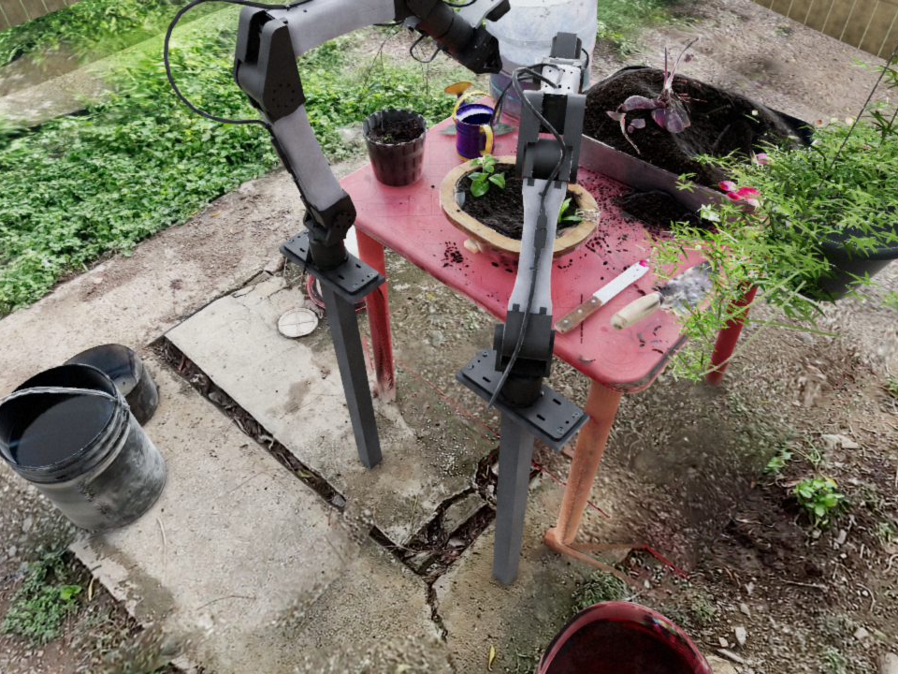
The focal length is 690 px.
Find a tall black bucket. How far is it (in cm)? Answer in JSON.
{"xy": [94, 444], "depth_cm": 150.9}
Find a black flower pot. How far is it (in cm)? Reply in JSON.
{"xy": [386, 129], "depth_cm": 145.3}
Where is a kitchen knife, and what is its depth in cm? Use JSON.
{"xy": [618, 284], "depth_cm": 126.8}
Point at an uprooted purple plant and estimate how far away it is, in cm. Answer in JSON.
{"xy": [679, 115], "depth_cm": 139.5}
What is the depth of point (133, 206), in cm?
264.6
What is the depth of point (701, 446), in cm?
188.0
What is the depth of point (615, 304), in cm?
124.1
